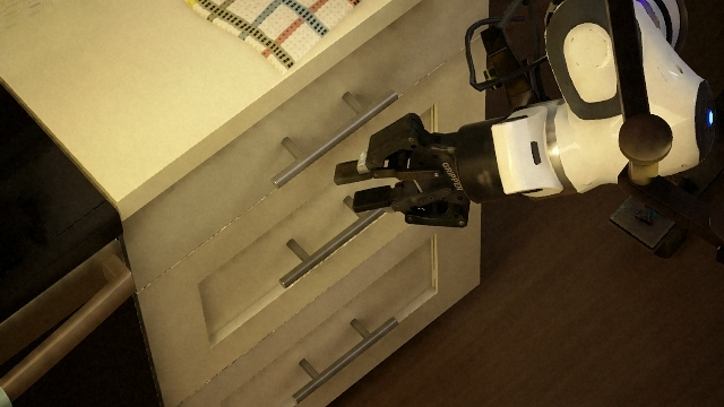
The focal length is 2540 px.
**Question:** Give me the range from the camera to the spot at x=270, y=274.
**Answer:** approx. 2.65 metres

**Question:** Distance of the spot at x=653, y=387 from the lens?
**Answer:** approx. 3.13 metres

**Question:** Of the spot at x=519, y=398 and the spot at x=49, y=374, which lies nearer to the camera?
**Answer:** the spot at x=49, y=374

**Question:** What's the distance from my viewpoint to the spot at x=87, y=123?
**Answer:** approx. 2.28 metres

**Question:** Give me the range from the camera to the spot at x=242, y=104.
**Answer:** approx. 2.28 metres

